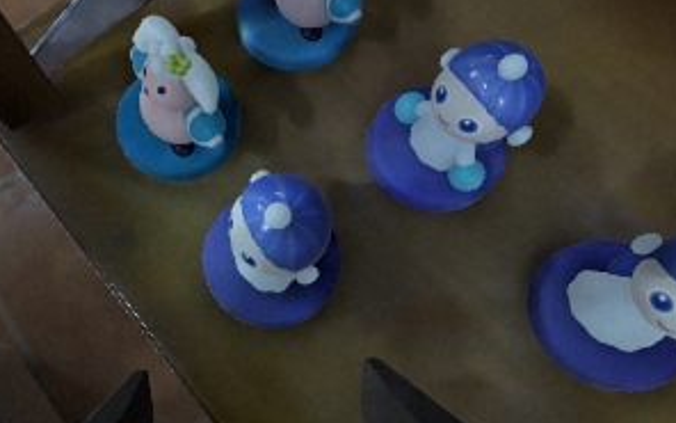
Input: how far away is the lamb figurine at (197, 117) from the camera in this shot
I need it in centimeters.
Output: Roughly 14.3 cm from the viewpoint.
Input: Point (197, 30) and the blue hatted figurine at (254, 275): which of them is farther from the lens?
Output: Point (197, 30), it's more distant.
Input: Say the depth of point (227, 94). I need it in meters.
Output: Around 0.169 m.
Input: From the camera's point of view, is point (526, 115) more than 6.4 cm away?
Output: yes
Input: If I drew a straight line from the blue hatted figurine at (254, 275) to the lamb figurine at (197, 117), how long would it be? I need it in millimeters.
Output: About 51 mm apart.
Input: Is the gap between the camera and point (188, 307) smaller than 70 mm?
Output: no
